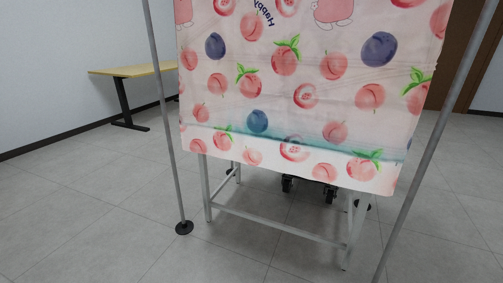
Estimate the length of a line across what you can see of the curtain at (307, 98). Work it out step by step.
Real size: about 98.2 cm
Edge pixels: (179, 98), (422, 98)
Size in the image = 422 - 179 = 243 px
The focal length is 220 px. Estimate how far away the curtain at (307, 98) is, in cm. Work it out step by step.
Depth = focal length * real size / size in the image = 220 * 98.2 / 243 = 88.9 cm
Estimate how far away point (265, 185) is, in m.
1.858
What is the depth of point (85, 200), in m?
1.682
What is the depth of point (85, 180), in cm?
191.2
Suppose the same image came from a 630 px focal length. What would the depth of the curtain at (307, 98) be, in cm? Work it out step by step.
Depth = focal length * real size / size in the image = 630 * 98.2 / 243 = 254.6 cm
